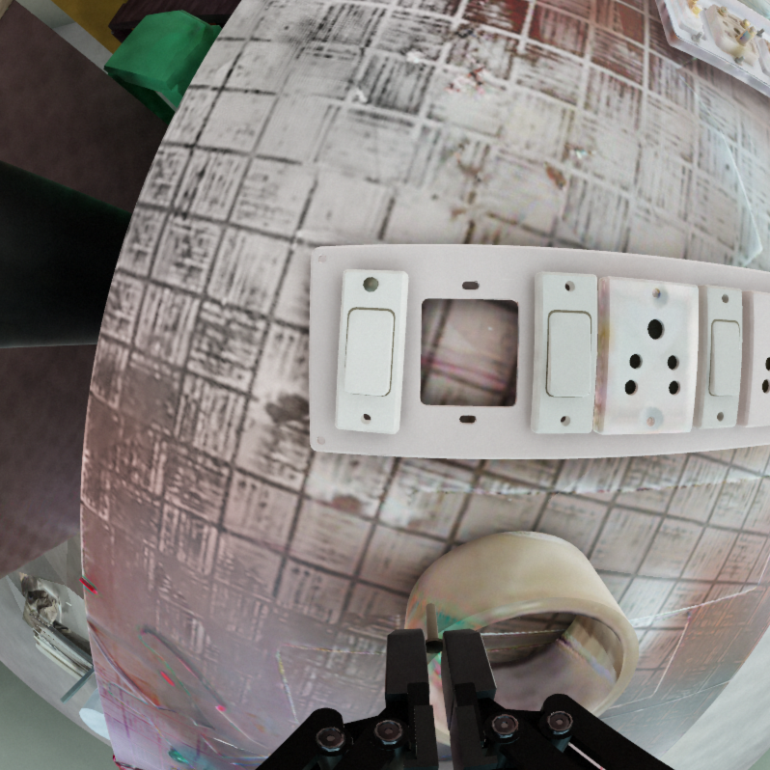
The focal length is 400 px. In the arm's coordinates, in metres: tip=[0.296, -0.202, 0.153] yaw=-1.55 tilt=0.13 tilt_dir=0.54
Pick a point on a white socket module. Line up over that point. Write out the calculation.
White socket module: pixel (631, 351)
Where the gripper would land: (424, 511)
Error right in the picture ≈ 0.072 m
Error up in the picture ≈ 0.068 m
Picture right, in the arm's axes = (cos(yaw), sin(yaw)) = (cos(-1.55), sin(-1.55)) = (0.021, -1.000)
Picture up, in the arm's axes = (-sin(yaw), cos(yaw)) = (1.000, 0.021)
Move = error right × picture right + error up × picture up = 0.072 × (0.021, -1.000) + 0.068 × (1.000, 0.021) = (0.070, -0.071) m
Target = tip + move = (0.296, -0.202) + (0.070, -0.071) = (0.366, -0.273) m
Length of the move = √(0.070² + (-0.071)²) = 0.100 m
Lined up already (within 0.02 m)? 0.100 ≥ 0.02, so no
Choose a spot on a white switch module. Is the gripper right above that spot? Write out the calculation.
White switch module: pixel (556, 354)
Where the gripper would land: (424, 511)
Error right in the picture ≈ 0.043 m
Error up in the picture ≈ 0.066 m
Picture right, in the arm's axes = (cos(yaw), sin(yaw)) = (cos(-1.55), sin(-1.55)) = (0.021, -1.000)
Picture up, in the arm's axes = (-sin(yaw), cos(yaw)) = (1.000, 0.021)
Move = error right × picture right + error up × picture up = 0.043 × (0.021, -1.000) + 0.066 × (1.000, 0.021) = (0.067, -0.042) m
Target = tip + move = (0.296, -0.202) + (0.067, -0.042) = (0.363, -0.244) m
Length of the move = √(0.067² + (-0.042)²) = 0.079 m
Lined up (within 0.02 m)? 0.079 ≥ 0.02, so no
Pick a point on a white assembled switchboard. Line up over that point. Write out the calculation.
White assembled switchboard: pixel (687, 13)
Where the gripper would land: (424, 511)
Error right in the picture ≈ 0.155 m
Error up in the picture ≈ 0.259 m
Picture right, in the arm's axes = (cos(yaw), sin(yaw)) = (cos(-1.55), sin(-1.55)) = (0.021, -1.000)
Picture up, in the arm's axes = (-sin(yaw), cos(yaw)) = (1.000, 0.021)
Move = error right × picture right + error up × picture up = 0.155 × (0.021, -1.000) + 0.259 × (1.000, 0.021) = (0.262, -0.150) m
Target = tip + move = (0.296, -0.202) + (0.262, -0.150) = (0.558, -0.352) m
Length of the move = √(0.262² + (-0.150)²) = 0.302 m
Lined up already (within 0.02 m)? 0.302 ≥ 0.02, so no
